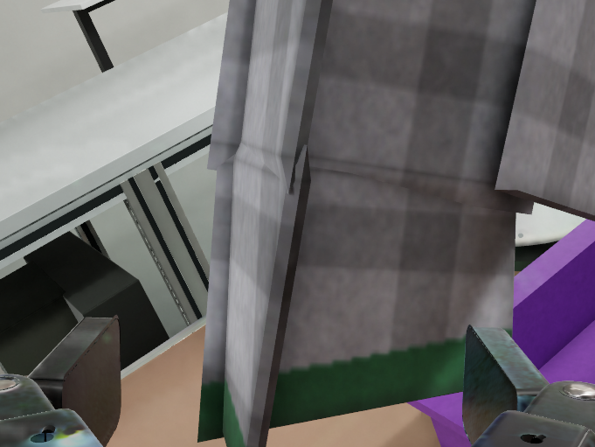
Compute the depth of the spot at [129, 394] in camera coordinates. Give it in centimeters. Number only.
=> 64.5
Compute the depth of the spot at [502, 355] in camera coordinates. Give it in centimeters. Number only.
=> 13.4
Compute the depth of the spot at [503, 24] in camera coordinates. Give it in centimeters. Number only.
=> 17.3
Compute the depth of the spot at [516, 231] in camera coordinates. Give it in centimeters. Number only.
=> 58.1
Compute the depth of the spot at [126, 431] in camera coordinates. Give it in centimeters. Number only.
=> 60.2
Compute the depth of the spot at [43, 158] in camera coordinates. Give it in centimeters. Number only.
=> 143.1
